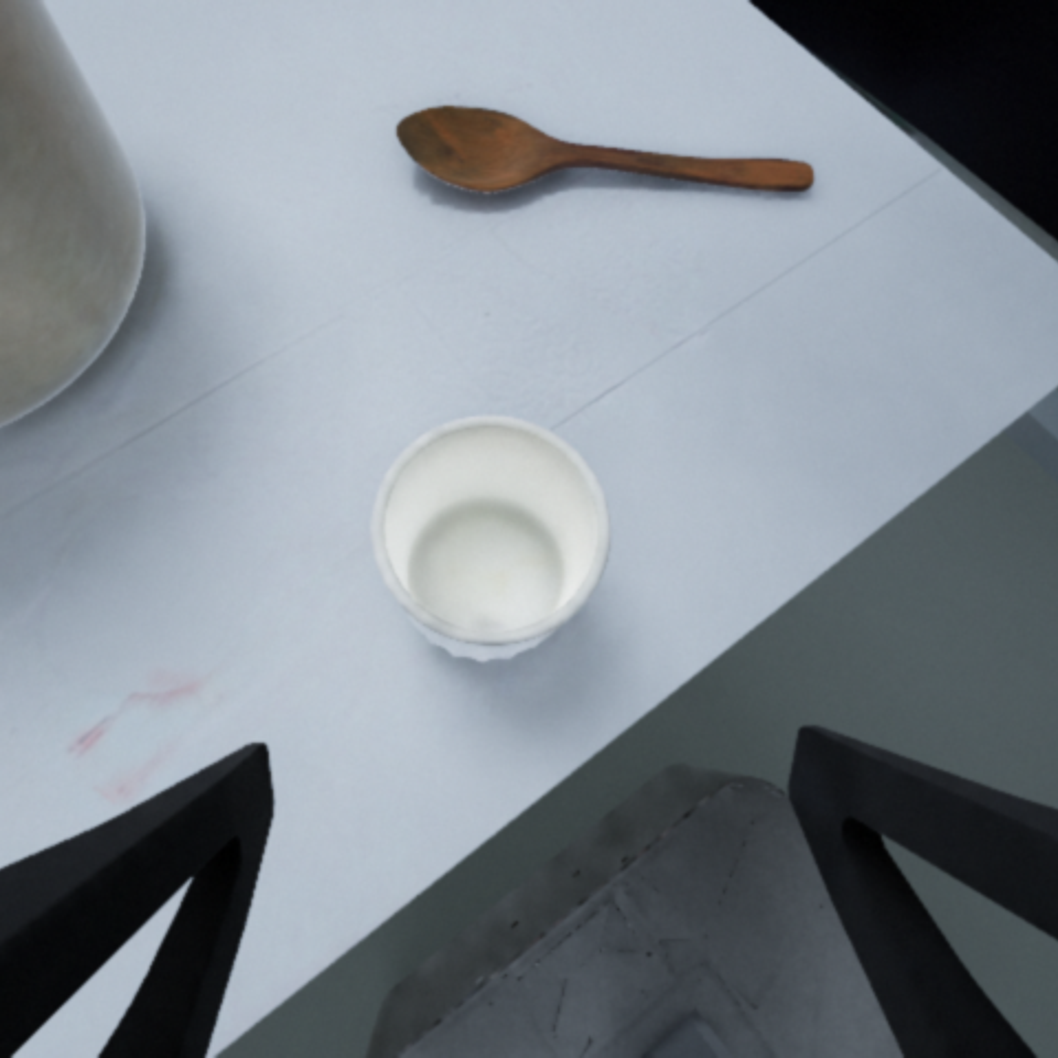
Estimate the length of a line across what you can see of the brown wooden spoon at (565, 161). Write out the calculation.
Physical size ≈ 17.0 cm
Opposite edges: (397, 138), (772, 191)
Size in pixels = √((772 - 397)² + (191 - 138)²) = 379 px
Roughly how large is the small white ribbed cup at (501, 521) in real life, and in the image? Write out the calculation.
Physical size ≈ 6.4 cm
Opposite edges: (397, 603), (583, 459)
Size in pixels = √((583 - 397)² + (603 - 459)²) = 235 px
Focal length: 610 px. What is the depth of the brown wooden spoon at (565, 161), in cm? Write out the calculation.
Distance from the camera = focal length · physical size / size in pixels = 610 · 17.0 / 379 = 27.4 cm
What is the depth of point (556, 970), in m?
0.552
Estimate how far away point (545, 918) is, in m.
0.590
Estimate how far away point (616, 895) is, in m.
0.569
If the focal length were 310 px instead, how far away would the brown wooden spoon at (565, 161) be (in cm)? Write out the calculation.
Distance from the camera = focal length · physical size / size in pixels = 310 · 17.0 / 379 = 13.9 cm
